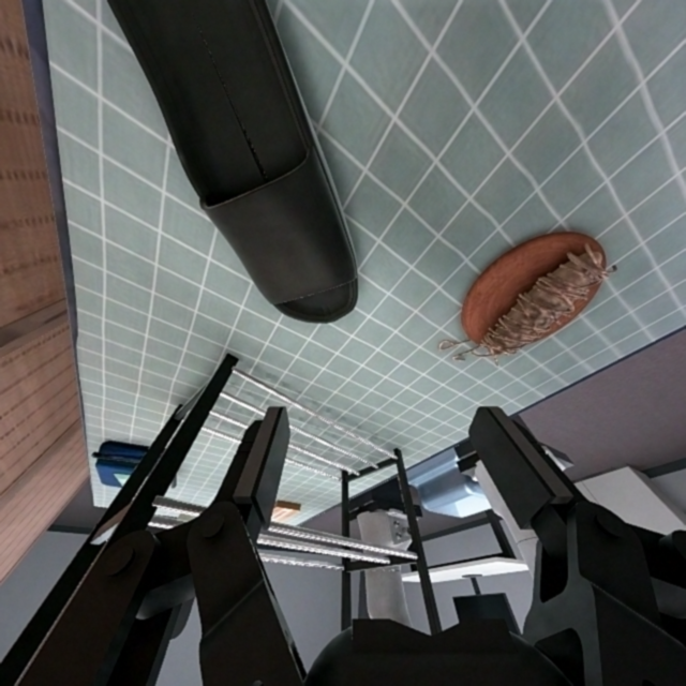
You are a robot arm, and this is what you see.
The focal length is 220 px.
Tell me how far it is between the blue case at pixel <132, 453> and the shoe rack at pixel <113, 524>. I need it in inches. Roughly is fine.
14
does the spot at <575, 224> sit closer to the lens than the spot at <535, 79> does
No
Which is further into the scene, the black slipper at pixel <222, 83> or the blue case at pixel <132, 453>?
blue case
